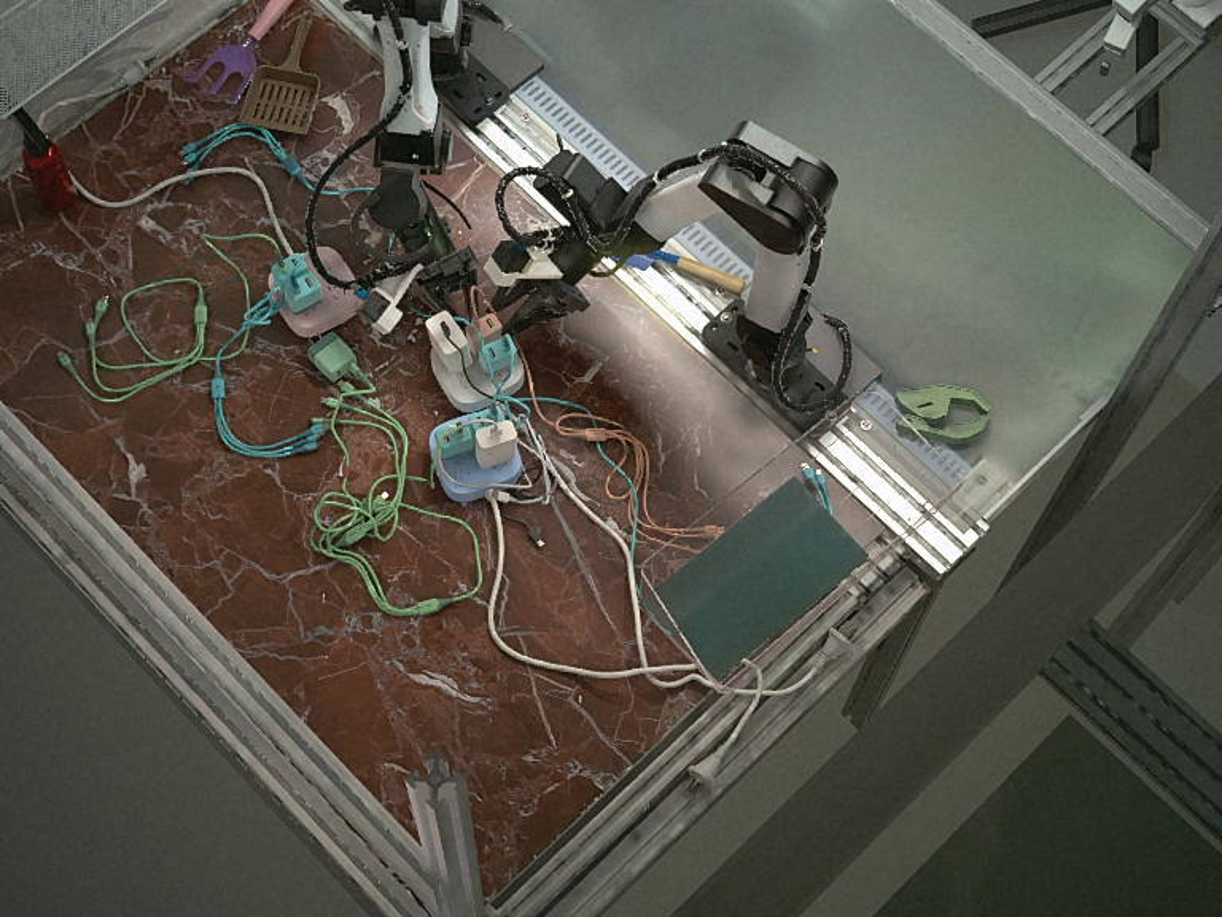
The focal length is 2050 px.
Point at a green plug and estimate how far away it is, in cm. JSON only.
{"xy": [336, 355], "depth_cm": 249.7}
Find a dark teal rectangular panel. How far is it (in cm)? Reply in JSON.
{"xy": [732, 604], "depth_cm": 204.4}
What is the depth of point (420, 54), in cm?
233.0
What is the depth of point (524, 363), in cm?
249.6
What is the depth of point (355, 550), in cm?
242.7
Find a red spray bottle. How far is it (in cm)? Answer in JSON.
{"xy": [46, 174], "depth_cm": 251.2}
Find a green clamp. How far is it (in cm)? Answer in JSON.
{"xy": [923, 400], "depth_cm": 250.8}
